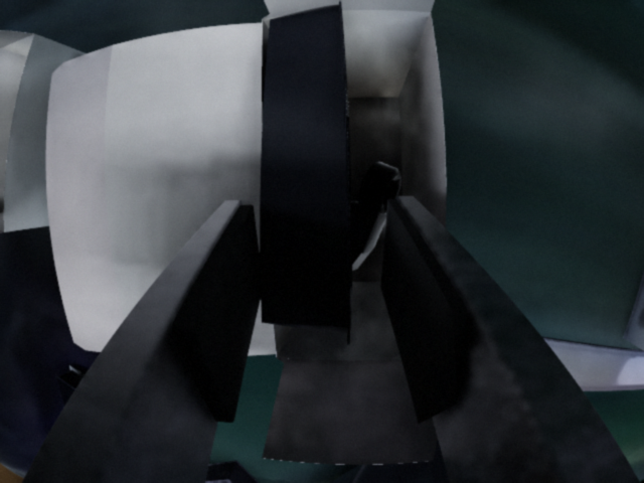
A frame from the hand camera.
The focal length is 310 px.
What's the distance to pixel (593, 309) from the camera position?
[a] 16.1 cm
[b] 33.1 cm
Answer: a
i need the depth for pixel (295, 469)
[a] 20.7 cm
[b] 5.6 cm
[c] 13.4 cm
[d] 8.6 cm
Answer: a
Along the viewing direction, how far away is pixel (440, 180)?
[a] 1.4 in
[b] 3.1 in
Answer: b
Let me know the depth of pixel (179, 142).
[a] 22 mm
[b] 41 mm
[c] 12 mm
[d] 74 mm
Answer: d
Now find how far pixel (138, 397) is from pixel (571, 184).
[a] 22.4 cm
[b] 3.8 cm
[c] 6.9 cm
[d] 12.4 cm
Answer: a
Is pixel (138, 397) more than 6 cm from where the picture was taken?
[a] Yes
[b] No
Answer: b
